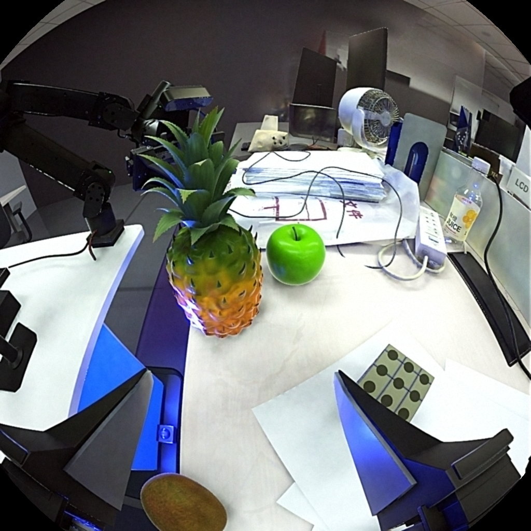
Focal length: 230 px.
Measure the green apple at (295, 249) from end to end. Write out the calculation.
Physical span ≈ 8.0 cm
Endpoints: (295, 223), (295, 285)
Apparent span = 285 - 223 = 62 px
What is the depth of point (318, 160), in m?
0.505
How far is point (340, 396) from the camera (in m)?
0.084
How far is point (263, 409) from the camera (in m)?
0.191
